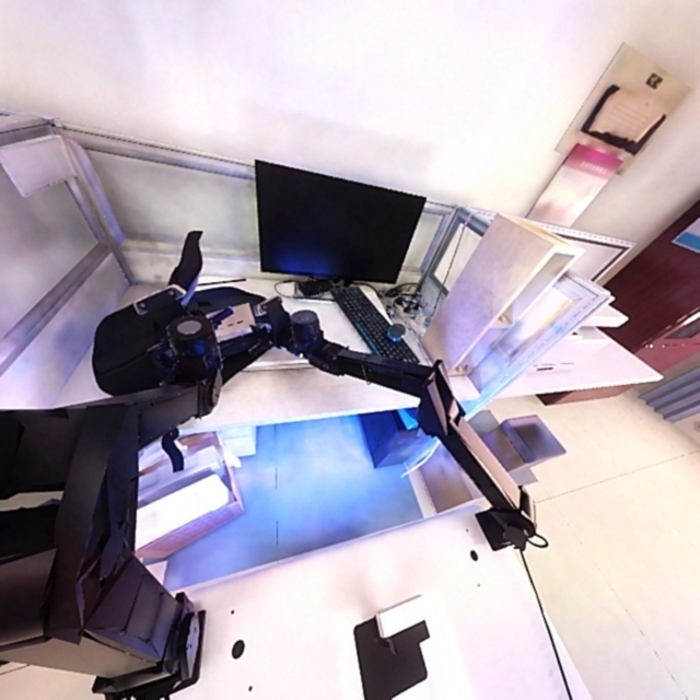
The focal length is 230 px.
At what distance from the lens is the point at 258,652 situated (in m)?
0.359

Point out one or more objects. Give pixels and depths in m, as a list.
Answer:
- black keyboard (358, 302): 0.948 m
- black monitor (361, 232): 0.823 m
- carton (234, 510): 0.970 m
- power strip (418, 318): 1.009 m
- small wooden desk shelf (510, 288): 0.624 m

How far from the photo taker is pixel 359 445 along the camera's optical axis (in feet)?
4.597

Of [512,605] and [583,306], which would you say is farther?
[583,306]

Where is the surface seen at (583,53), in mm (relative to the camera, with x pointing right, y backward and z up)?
(725, -721, 922)

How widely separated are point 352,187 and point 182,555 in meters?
1.514

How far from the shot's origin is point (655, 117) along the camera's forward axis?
0.901m

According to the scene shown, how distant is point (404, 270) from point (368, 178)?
0.406m

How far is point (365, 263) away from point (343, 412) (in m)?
0.574

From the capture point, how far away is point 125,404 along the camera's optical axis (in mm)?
159

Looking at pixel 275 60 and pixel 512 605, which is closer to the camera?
pixel 512 605

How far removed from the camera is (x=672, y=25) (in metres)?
0.722

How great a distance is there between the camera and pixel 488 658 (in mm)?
407

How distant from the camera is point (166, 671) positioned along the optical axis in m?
0.243

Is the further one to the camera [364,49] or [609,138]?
[609,138]

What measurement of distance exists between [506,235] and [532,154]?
1.962ft

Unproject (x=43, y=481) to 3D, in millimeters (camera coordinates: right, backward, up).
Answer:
(-190, -144, -82)

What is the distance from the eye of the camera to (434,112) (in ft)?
2.441
